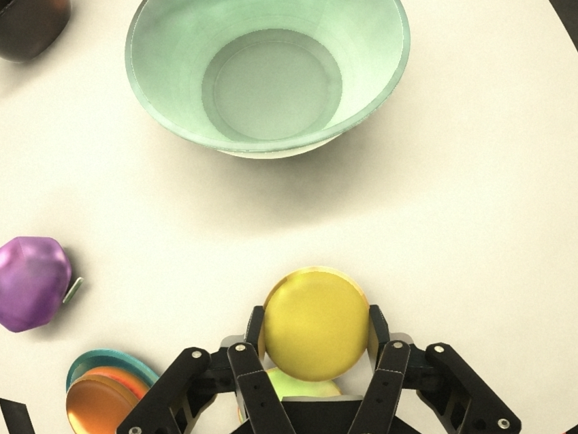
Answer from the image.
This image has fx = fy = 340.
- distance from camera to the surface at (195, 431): 20 cm
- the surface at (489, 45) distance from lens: 24 cm
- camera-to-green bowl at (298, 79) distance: 24 cm
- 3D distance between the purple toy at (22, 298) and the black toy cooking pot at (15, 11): 25 cm
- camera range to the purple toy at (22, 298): 17 cm
